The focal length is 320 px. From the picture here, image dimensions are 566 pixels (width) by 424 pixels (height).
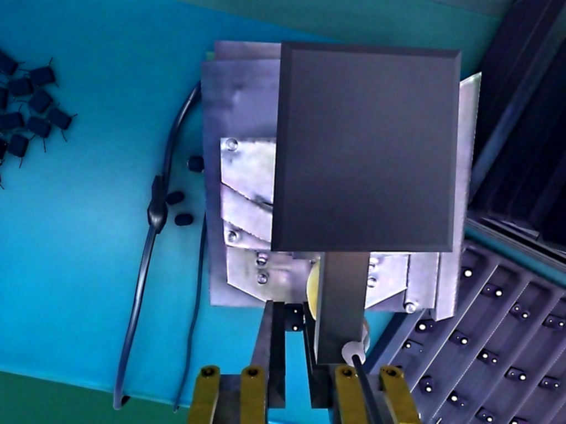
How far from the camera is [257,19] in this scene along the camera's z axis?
270 millimetres

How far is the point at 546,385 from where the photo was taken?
31.7cm

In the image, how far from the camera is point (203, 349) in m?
0.325

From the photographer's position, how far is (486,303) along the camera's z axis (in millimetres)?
305

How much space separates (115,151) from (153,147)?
0.035 meters

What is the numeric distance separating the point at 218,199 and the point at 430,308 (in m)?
0.174

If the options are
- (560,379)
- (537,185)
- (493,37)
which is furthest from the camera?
(560,379)

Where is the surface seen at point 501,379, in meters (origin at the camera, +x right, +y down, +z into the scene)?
(0.219, 0.168, 0.321)

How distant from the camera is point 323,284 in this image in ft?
0.309

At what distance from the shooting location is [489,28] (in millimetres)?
271

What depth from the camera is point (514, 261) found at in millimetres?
308

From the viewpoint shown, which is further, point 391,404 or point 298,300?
point 298,300

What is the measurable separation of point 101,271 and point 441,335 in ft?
1.092

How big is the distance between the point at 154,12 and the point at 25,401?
5.004ft

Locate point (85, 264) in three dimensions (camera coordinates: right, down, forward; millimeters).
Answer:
(-191, 51, 309)

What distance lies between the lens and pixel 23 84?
0.275 m

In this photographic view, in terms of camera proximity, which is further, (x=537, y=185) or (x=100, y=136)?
(x=100, y=136)
